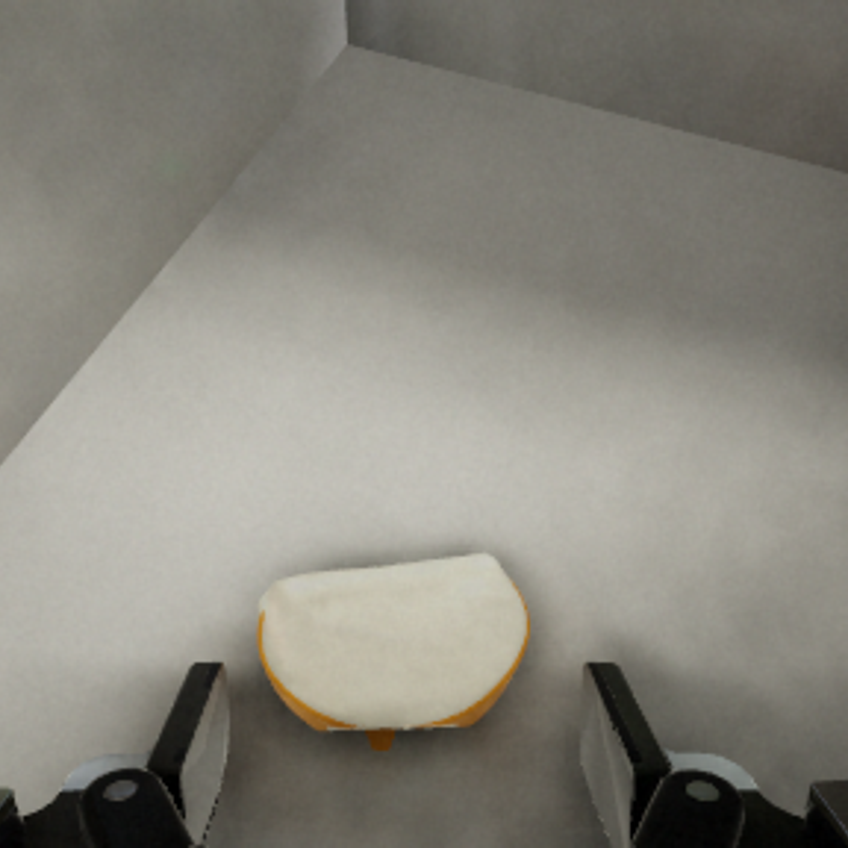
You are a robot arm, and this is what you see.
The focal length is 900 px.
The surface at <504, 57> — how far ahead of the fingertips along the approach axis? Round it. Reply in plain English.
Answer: Roughly 17cm ahead of the tips.
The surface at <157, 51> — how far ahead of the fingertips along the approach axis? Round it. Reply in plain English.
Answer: Roughly 9cm ahead of the tips.
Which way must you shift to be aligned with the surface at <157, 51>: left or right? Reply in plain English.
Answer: Left for the surface at <157, 51>.
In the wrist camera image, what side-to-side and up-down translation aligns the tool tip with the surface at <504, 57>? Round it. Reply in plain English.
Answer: Shift it 4cm to the right and 15cm up.
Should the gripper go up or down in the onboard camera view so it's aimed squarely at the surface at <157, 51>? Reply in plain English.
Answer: Go up to aim at the surface at <157, 51>.
